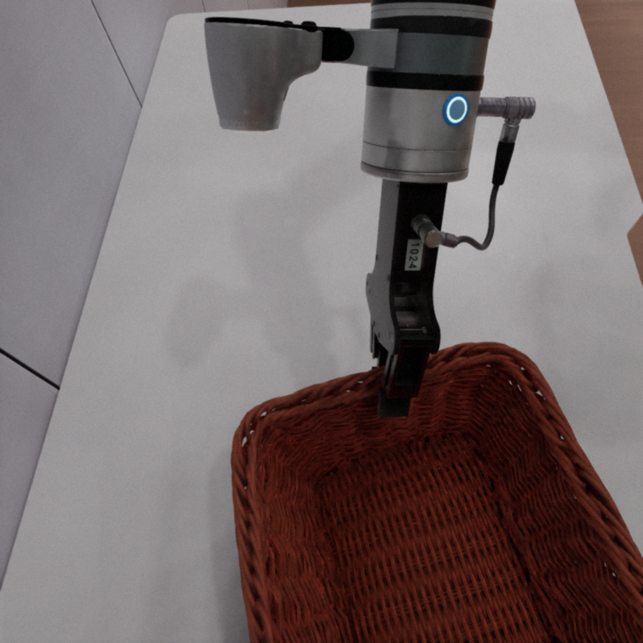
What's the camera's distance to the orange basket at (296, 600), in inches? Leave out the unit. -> 12.4
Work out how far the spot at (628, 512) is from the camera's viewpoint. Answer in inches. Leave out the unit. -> 16.4
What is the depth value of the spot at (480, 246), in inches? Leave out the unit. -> 10.7
